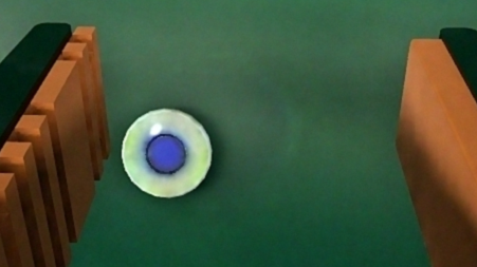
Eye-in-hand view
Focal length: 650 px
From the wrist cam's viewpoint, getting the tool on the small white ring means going down.
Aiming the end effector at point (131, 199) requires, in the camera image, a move down.
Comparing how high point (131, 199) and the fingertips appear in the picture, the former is lower.
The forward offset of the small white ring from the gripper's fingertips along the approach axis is 0.02 m.
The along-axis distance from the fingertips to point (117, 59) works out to 0.03 m.
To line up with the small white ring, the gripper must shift left.
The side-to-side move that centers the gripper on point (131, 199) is 0.02 m to the left.
